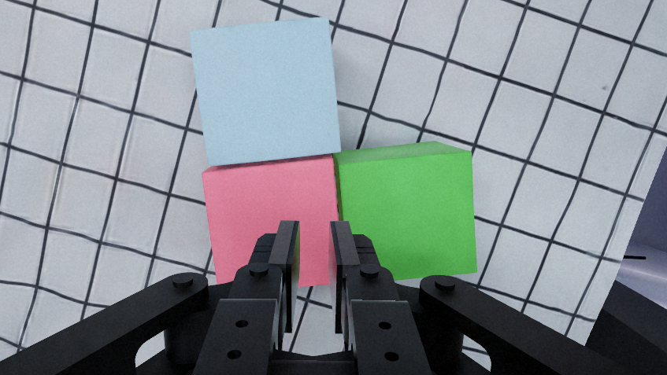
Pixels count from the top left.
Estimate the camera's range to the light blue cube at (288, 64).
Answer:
22.4cm
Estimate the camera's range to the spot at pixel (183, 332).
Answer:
10.6cm
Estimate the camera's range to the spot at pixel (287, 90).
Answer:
22.6cm
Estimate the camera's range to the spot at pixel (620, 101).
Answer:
30.7cm
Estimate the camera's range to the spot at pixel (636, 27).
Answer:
29.7cm
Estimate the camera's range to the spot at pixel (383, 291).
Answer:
10.8cm
